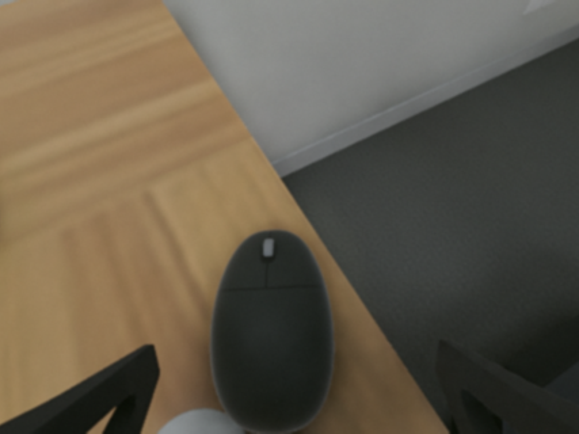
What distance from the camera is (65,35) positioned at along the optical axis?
364 millimetres

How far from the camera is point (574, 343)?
2.177 ft

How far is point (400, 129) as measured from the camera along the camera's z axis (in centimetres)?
124.8

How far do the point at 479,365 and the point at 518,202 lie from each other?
1268 mm

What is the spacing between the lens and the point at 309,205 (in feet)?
3.574

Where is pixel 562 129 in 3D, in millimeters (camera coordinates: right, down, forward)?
(1172, -375, 1200)

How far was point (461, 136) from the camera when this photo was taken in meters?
1.212

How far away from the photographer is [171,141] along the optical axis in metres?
0.265

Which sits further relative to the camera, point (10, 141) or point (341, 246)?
point (341, 246)

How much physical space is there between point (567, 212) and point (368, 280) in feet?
2.582

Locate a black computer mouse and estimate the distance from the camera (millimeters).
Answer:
[286,356], 134 millimeters

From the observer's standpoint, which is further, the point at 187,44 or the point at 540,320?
the point at 540,320

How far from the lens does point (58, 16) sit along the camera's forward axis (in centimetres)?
38.8

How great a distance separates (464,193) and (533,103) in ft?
2.117

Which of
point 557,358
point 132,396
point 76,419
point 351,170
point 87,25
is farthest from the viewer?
point 351,170

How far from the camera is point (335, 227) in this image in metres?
1.040

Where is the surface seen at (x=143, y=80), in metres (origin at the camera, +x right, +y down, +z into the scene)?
(-0.164, -0.153, 0.311)

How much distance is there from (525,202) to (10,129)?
140.0cm
